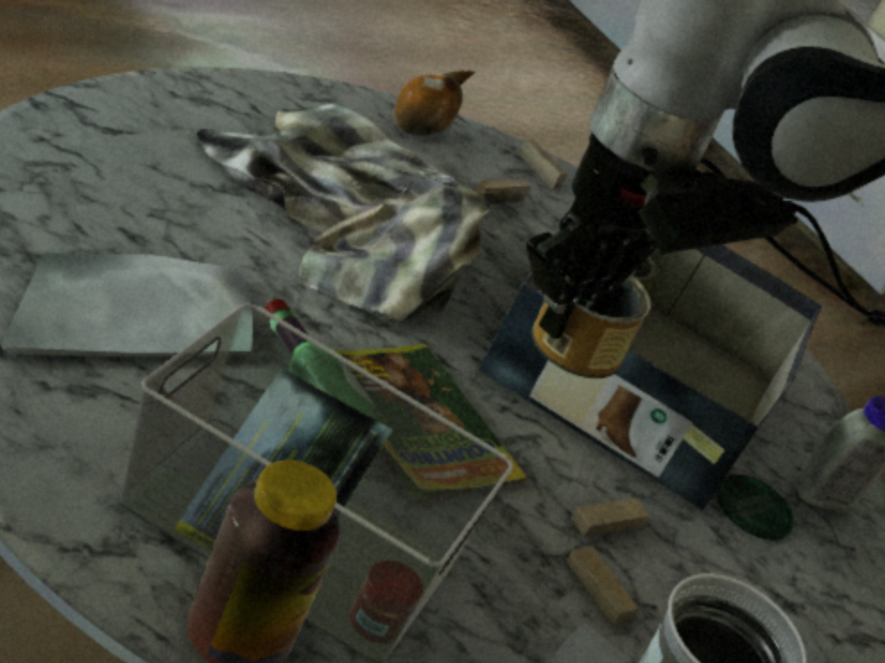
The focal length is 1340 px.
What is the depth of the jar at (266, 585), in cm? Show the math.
Physical size ≈ 7.9 cm
Edges: (206, 562), (311, 602)
Apparent size = sqrt((311 - 206)^2 + (602 - 562)^2) = 112 px
Distance = focal length * physical size / apparent size = 1340 * 7.9 / 112 = 94.5 cm
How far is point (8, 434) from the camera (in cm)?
104.8
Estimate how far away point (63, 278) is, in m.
1.195
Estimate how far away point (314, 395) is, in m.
1.081
